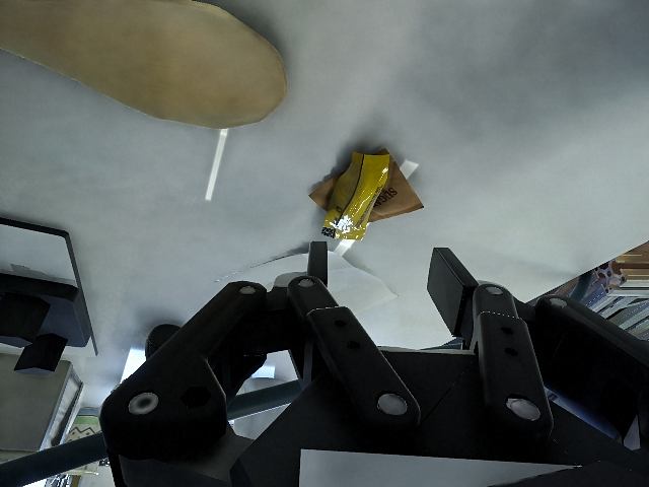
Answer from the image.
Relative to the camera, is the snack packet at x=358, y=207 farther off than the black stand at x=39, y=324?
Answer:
no
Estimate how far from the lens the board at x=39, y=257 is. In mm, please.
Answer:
Approximately 294 mm.
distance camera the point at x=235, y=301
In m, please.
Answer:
It's roughly 0.112 m from the lens.
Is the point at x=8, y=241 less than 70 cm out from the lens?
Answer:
yes
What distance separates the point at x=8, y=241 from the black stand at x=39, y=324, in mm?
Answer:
Looks like 82 mm.
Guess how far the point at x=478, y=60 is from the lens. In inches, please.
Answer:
Approximately 6.6 in.
